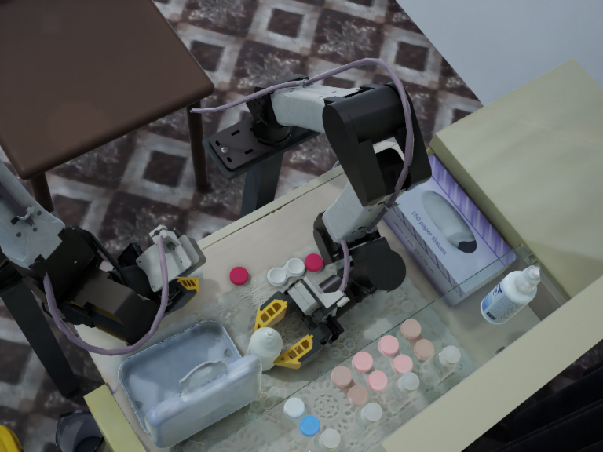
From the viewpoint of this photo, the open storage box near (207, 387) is 90.9 cm away.
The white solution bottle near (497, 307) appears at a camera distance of 100.7 cm.
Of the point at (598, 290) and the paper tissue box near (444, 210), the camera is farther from the paper tissue box near (444, 210).
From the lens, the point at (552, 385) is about 184.9 cm away.
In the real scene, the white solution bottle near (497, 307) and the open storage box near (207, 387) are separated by 39.6 cm, point to point.
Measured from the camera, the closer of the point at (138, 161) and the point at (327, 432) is the point at (327, 432).
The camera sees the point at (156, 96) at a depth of 155.6 cm.
